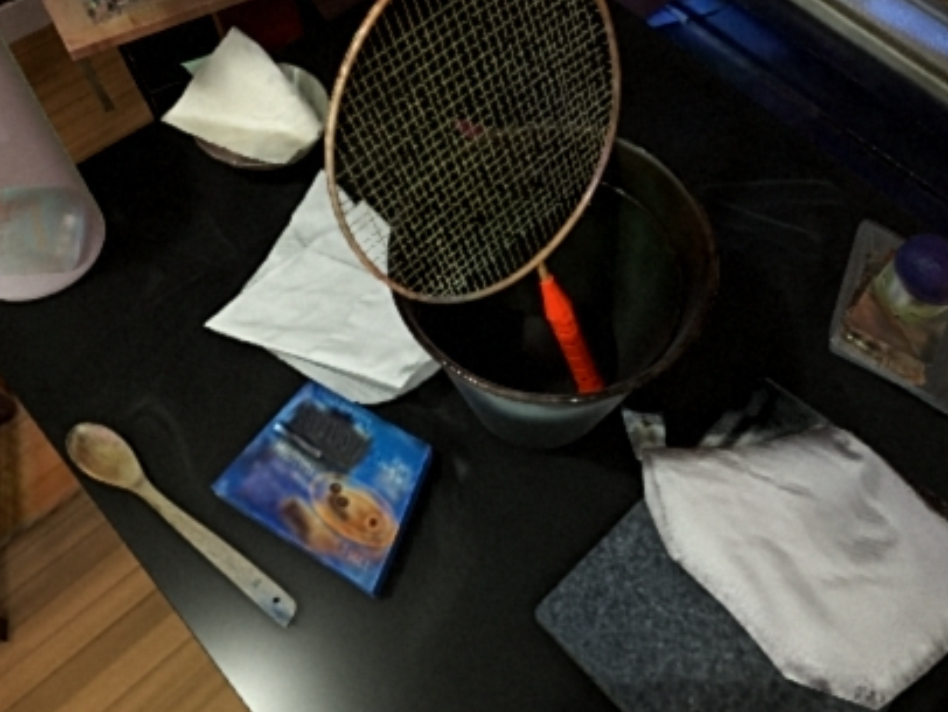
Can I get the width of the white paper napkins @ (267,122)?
roughly 13.6 cm
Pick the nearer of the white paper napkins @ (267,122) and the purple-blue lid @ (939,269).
the purple-blue lid
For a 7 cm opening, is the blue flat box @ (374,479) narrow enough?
no
